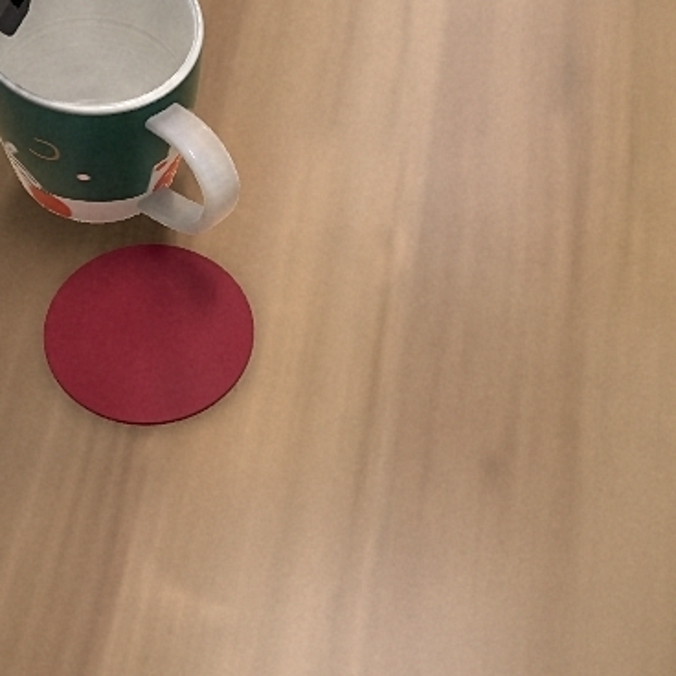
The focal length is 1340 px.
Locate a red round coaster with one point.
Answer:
(146, 337)

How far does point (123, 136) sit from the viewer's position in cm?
51.9

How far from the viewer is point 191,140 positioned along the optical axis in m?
0.51

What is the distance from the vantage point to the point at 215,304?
0.59 metres

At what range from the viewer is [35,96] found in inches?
19.72

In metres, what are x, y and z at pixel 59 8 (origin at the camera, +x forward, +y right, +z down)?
(0.567, -0.115, -0.137)

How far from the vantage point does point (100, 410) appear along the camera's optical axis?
55.7cm

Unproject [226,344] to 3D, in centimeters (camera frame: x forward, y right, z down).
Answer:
(57.6, -4.7, 0.3)

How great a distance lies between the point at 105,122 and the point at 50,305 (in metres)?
0.10

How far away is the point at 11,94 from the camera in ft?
1.66

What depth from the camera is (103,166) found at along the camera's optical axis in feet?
1.75

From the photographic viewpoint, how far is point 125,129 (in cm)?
51.6

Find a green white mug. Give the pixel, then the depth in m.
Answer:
(57,109), 0.501 m
